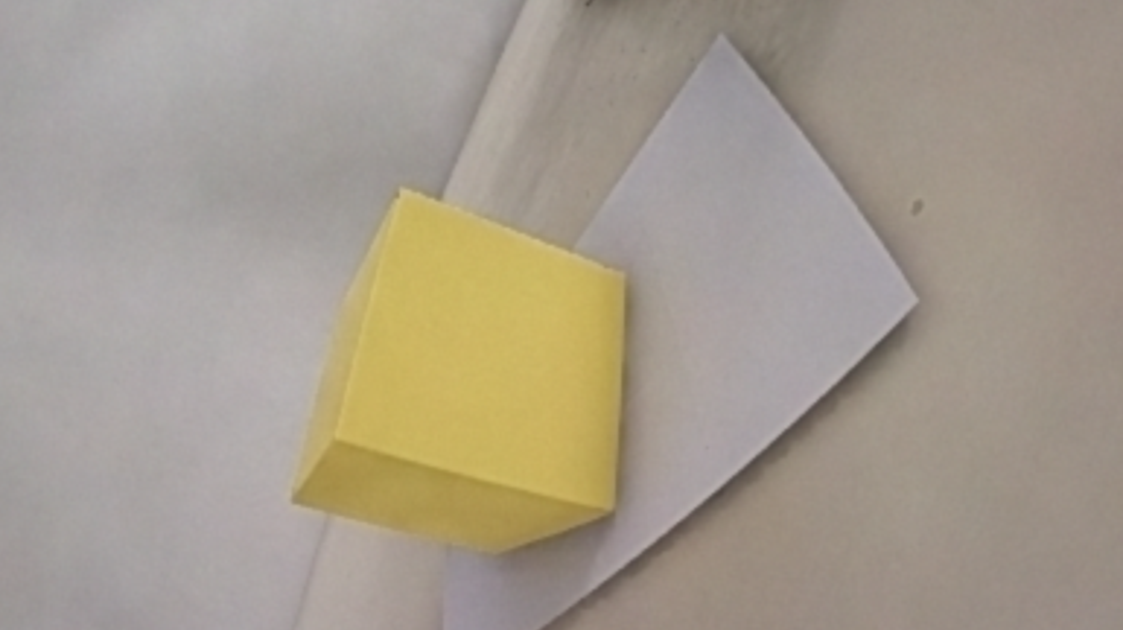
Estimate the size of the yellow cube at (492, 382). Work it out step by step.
Physical size ≈ 7.0 cm
Opposite edges: (329, 342), (621, 415)
Size in pixels = √((621 − 329)² + (415 − 342)²) = 301 px
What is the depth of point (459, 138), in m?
0.452
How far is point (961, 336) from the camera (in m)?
0.079
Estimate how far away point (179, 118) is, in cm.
41.6
